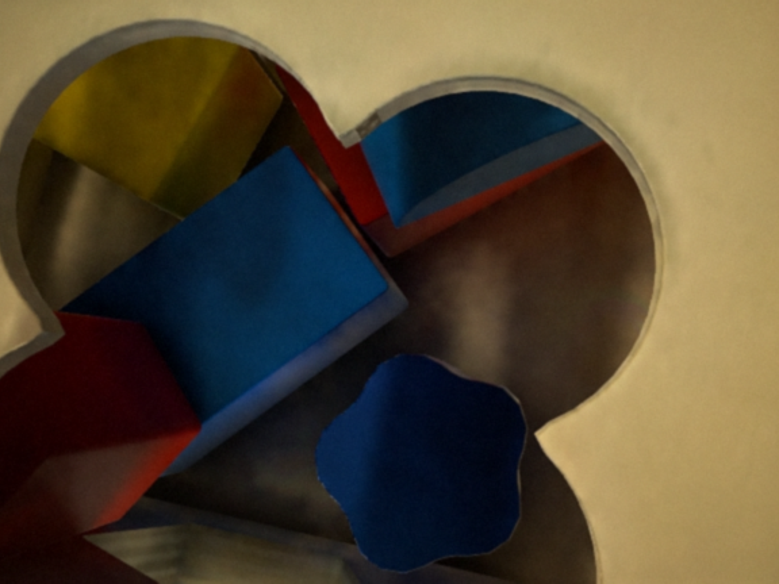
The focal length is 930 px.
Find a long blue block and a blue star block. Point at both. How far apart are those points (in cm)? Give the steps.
Long blue block: at (231, 271), depth ≈ 14.6 cm
Blue star block: at (391, 473), depth ≈ 13.3 cm
Difference in the image plane ≈ 3.9 cm
Depth difference = 14.6 − 13.3 = 1.3 cm
Distance = √(difference in the image plane² + depth difference²) = √(3.9² + 1.3²) = 4.1 cm
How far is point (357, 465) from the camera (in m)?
0.13
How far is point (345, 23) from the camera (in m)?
0.05
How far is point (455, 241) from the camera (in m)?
0.17
